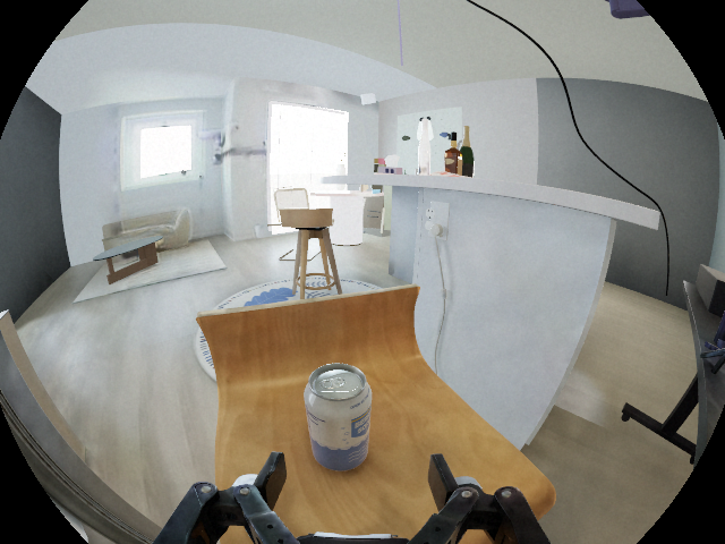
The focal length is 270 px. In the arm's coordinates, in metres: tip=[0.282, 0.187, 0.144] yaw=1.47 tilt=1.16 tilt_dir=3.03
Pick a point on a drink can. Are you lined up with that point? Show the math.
Drink can: pixel (348, 419)
Spot straight below the gripper: (356, 516)
Offset right in the image: about -0.008 m
Offset up in the image: about 0.062 m
Image right, in the arm's axes = (cos(yaw), sin(yaw)) = (cos(1.47), sin(1.47)) = (0.101, 0.995)
Image up, in the arm's axes = (-sin(yaw), cos(yaw)) = (-0.995, 0.101)
Move = offset right * image right + offset up * image up = -0.008 * (0.101, 0.995) + 0.062 * (-0.995, 0.101) = (-0.062, -0.002) m
New position = tip + move = (0.282, 0.187) + (-0.062, -0.002) = (0.220, 0.185) m
Length of the move = sqrt((-0.062)^2 + (-0.002)^2) = 0.062 m
Lined up (within 0.02 m)? 0.062 >= 0.02, so no
